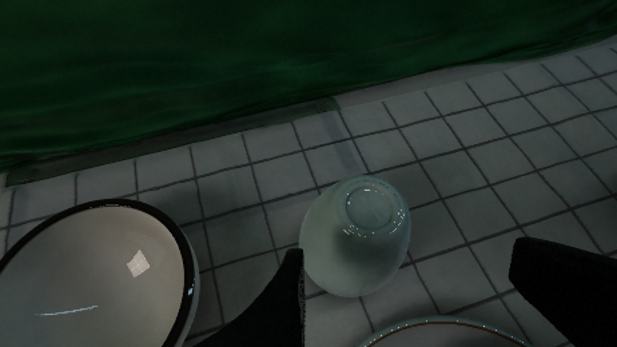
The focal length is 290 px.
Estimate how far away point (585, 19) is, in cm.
31.7
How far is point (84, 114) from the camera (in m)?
0.230
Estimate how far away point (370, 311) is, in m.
0.195
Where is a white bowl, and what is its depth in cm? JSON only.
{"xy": [40, 312], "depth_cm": 17.0}
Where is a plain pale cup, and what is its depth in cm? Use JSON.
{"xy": [353, 236], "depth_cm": 14.2}
